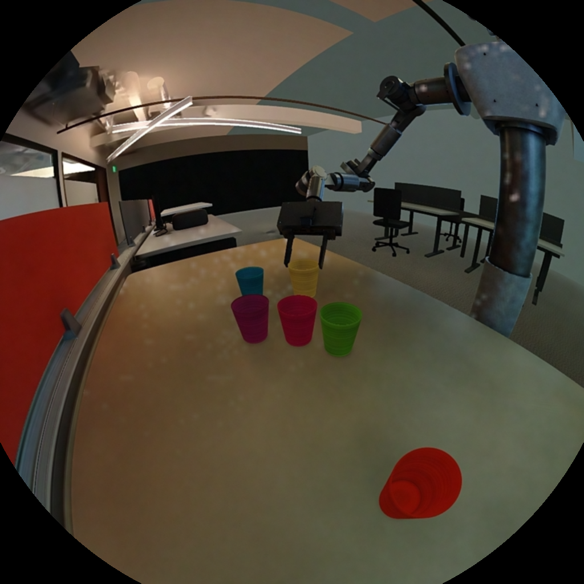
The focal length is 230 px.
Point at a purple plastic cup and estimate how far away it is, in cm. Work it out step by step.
Pixel: (250, 310)
Edges: (250, 294), (250, 343)
Size in pixels = 343 - 294 = 49 px
Real size ≈ 10.2 cm
Distance from the camera = focal length · real size / size in pixels = 230 · 10.2 / 49 = 47.9 cm
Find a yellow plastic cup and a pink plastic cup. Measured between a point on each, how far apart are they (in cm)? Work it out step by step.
Yellow plastic cup: at (304, 280), depth ≈ 51.8 cm
Pink plastic cup: at (297, 329), depth ≈ 41.0 cm
Difference across the image ≈ 9.7 cm
Depth difference = 51.8 - 41.0 = 10.8 cm
Total distance = √(difference across the image² + depth difference²) = √(9.7² + 10.8²) = 14.5 cm
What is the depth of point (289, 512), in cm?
16.8
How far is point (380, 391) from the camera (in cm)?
32.3
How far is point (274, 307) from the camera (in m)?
0.580
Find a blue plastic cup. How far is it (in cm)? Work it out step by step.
Pixel: (246, 280)
Edges: (237, 281), (263, 281)
Size in pixels = 263 - 237 = 26 px
Real size ≈ 6.6 cm
Distance from the camera = focal length · real size / size in pixels = 230 · 6.6 / 26 = 58.4 cm
